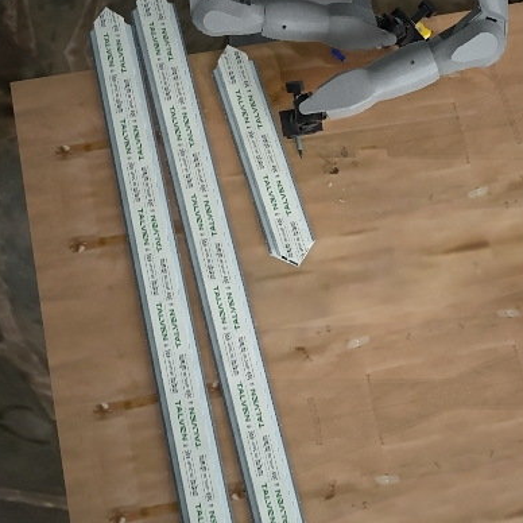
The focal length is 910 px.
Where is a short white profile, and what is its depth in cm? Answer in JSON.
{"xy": [291, 219], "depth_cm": 230.7}
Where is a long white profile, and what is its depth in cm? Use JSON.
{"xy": [112, 73], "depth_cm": 236.1}
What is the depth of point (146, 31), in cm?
239.6
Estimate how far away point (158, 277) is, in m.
2.245
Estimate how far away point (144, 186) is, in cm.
229.6
